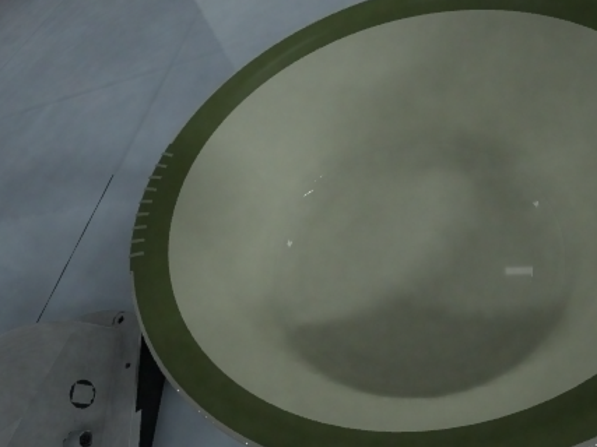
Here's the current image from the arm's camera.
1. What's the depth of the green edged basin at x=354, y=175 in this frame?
38.2cm
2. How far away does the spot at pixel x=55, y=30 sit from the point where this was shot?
128.4cm
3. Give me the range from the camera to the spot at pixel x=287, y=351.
25.8cm
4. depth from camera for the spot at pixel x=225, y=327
22.8cm
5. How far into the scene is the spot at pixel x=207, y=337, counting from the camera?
20.3cm
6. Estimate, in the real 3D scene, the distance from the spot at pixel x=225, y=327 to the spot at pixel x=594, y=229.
26.5cm
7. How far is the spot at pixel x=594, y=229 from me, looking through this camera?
21.0cm
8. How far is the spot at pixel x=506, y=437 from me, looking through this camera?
10.1cm
